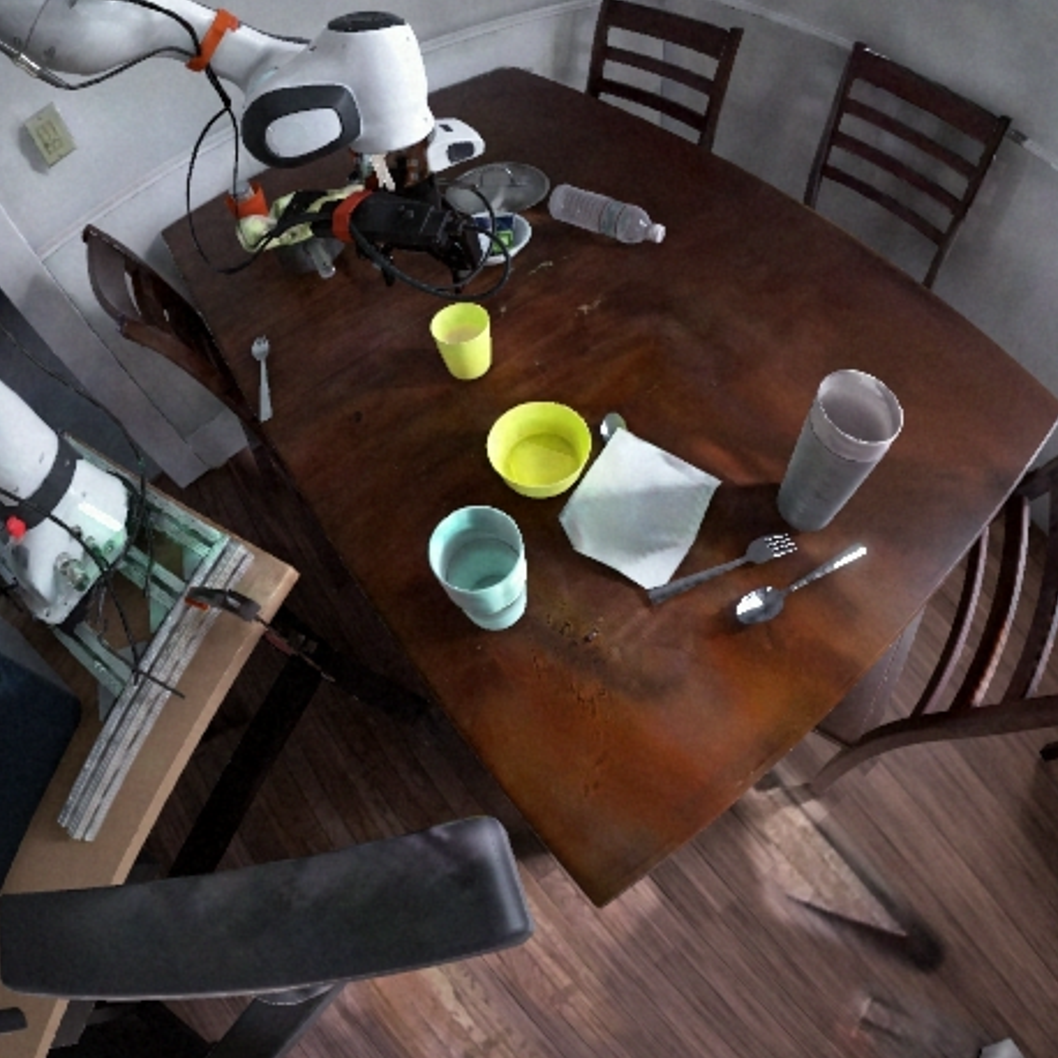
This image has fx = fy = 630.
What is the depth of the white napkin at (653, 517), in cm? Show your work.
Physical span ≈ 14.9 cm
Endpoints: (582, 478), (693, 540)
Span in pixels = √((693 − 582)² + (540 − 478)²) = 127 px
Distance from the camera = focal length × physical span / span in pixels = 630 × 14.9 / 127 = 73.9 cm
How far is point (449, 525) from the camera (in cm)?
58.6
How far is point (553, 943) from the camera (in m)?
1.134
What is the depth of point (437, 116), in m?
1.217
